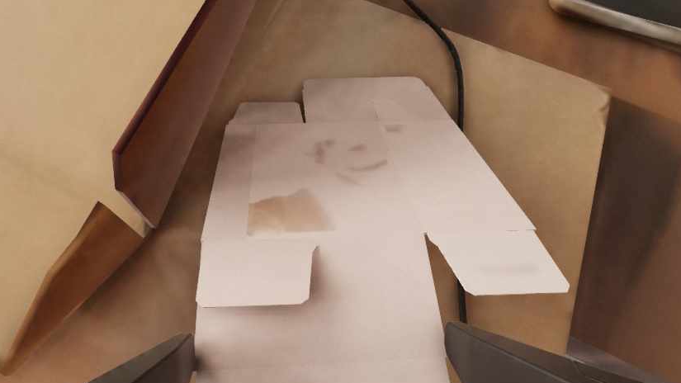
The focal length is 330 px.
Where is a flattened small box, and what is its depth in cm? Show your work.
Pixel: (335, 229)
Opposite edges: (200, 256), (537, 236)
Apparent size = √((537 − 200)² + (256 − 236)²) = 338 px
Real size ≈ 12.2 cm
Depth = focal length × real size ÷ apparent size = 330 × 12.2 ÷ 338 = 11.9 cm
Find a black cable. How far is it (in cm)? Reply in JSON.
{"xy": [461, 101], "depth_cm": 21.0}
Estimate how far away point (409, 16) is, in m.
0.253
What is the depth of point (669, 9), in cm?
25.2
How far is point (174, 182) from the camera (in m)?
0.162
